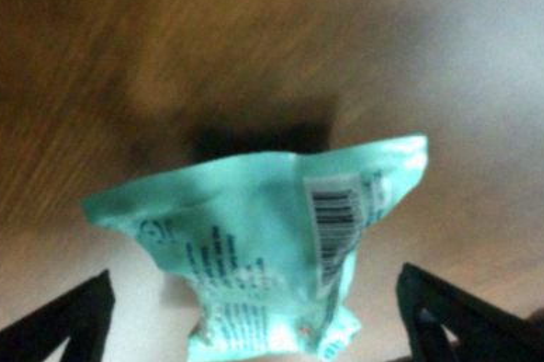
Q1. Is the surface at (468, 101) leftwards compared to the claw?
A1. no

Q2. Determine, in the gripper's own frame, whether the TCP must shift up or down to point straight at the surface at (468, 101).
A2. up

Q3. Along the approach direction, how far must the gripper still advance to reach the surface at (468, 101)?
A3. 0.6 centimetres

